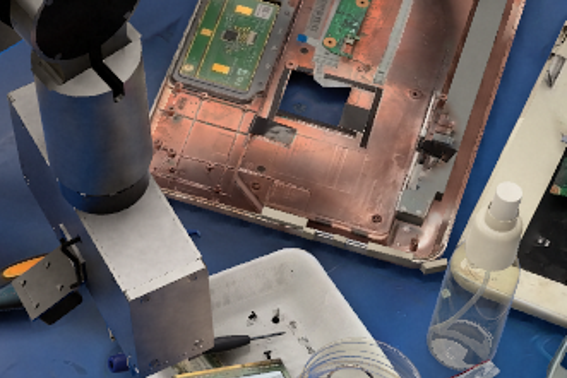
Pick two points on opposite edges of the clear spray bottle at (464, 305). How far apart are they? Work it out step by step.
Physical size ≈ 4.0 cm
Edge pixels: (438, 297), (507, 319)
Apparent size = √((507 − 438)² + (319 − 297)²) = 72 px
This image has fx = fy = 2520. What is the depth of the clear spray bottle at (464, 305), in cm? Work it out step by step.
Distance = focal length × physical size / apparent size = 2520 × 4.0 / 72 = 140.0 cm
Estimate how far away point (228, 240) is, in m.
1.50
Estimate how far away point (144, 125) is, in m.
1.21
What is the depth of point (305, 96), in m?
1.57
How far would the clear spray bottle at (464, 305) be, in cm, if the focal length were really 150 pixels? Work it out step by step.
Distance = focal length × physical size / apparent size = 150 × 4.0 / 72 = 8.3 cm
